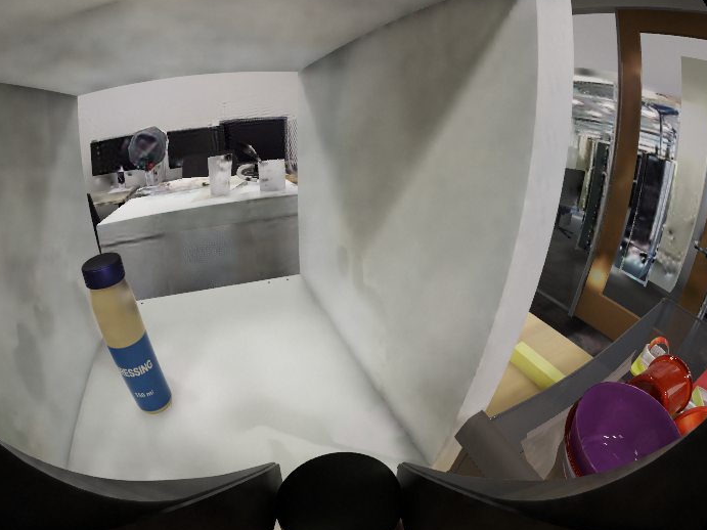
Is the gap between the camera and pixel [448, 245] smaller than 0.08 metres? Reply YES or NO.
NO
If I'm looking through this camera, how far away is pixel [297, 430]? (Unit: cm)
25.6
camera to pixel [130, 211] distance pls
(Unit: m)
0.609
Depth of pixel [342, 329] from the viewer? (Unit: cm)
38.0
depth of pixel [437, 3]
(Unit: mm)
137
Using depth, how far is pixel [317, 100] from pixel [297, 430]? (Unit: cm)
36.4
